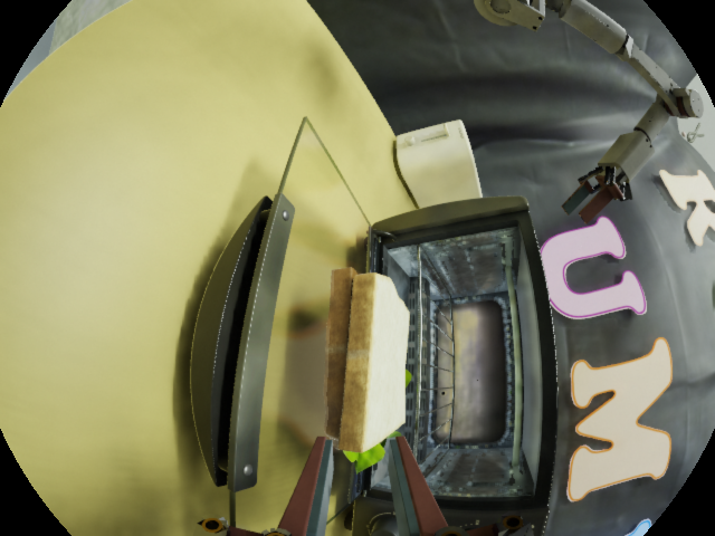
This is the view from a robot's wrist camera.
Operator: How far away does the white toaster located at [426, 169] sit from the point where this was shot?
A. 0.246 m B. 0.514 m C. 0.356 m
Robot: B.
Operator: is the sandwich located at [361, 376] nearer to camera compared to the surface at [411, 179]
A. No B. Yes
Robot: B.
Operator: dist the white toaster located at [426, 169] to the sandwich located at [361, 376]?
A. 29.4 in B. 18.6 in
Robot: B.
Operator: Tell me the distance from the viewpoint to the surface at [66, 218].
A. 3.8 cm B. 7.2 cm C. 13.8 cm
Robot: B.
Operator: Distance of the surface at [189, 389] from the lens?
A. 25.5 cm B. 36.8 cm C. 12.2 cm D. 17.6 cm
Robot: C.
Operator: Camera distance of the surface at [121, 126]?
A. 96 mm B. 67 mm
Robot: A.
